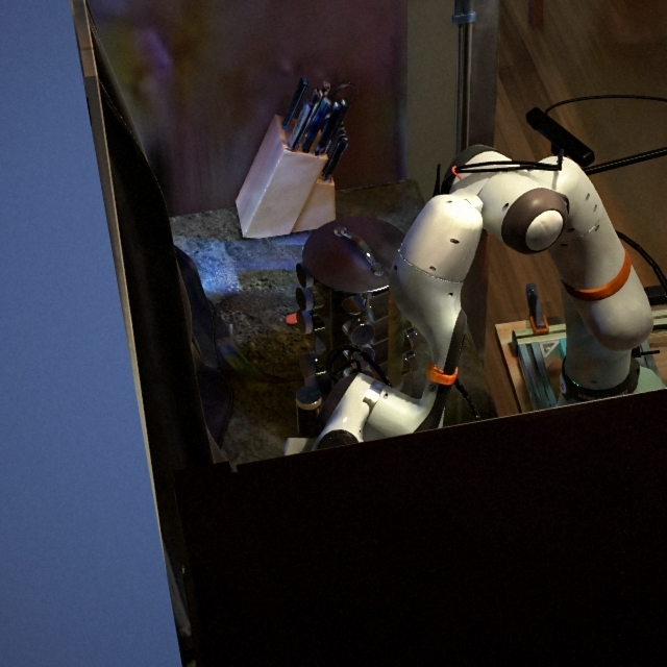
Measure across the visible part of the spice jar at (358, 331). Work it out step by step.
Real span ≈ 4.4 cm
Endpoints: (349, 338), (371, 323)
Apparent span = √((371 - 349)² + (338 - 323)²) = 27 px
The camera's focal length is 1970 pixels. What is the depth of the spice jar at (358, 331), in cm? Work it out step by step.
Depth = focal length · real span / apparent span = 1970 · 4.4 / 27 = 321.0 cm
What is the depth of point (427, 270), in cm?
293.7
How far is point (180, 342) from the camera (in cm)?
288.4
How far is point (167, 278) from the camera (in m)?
2.805
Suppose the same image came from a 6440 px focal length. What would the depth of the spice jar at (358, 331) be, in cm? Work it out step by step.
Depth = focal length · real span / apparent span = 6440 · 4.4 / 27 = 1049.5 cm
